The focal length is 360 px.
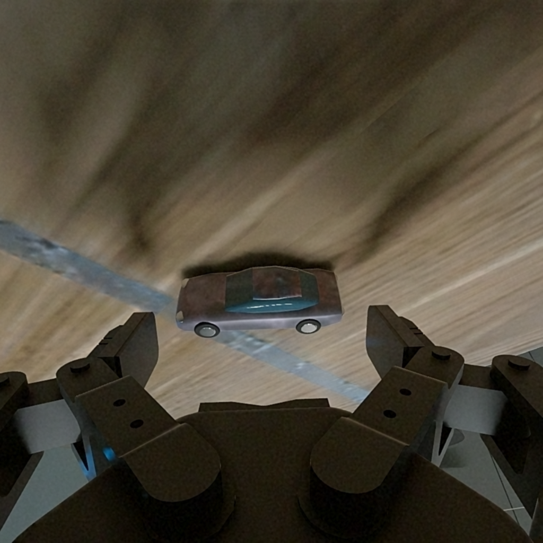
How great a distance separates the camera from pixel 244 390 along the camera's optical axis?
10.78 inches

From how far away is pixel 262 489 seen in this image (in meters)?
0.06

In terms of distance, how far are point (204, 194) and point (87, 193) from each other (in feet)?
0.14

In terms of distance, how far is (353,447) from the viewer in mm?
61

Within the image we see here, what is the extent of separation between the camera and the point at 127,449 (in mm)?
65

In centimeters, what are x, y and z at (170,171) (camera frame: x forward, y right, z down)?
(12.8, -3.6, -3.5)

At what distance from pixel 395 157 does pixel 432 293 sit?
9.1cm

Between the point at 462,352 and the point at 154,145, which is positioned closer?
the point at 154,145

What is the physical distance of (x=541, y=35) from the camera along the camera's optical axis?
101 millimetres

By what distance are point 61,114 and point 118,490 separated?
10.6 centimetres

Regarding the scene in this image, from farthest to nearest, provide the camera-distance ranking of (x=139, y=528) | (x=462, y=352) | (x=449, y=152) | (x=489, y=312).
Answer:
(x=462, y=352) > (x=489, y=312) > (x=449, y=152) > (x=139, y=528)

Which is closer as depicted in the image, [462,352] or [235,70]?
[235,70]

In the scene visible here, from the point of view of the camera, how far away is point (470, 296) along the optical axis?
19.4 cm

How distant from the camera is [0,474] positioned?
0.296 feet

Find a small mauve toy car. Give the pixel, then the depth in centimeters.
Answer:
(223, 294), 15.7 centimeters

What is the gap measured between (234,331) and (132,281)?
0.215 feet

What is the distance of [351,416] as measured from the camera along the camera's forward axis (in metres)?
0.07

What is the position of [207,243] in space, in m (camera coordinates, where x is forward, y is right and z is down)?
(0.156, -0.027, -0.012)
